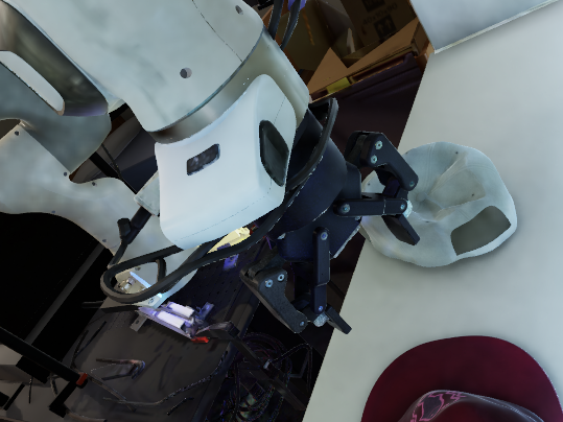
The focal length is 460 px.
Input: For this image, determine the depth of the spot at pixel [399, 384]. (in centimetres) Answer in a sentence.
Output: In camera coordinates, the spot at pixel [399, 384] has a depth of 47.3 centimeters.
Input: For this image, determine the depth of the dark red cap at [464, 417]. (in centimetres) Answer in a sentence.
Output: In camera coordinates, the dark red cap at [464, 417] has a depth of 33.7 centimeters.
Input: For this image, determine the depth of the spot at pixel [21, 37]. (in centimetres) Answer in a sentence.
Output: In camera coordinates, the spot at pixel [21, 37] has a depth of 23.4 centimeters.
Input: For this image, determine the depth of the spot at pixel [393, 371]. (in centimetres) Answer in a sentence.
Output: In camera coordinates, the spot at pixel [393, 371] has a depth of 49.2 centimeters.
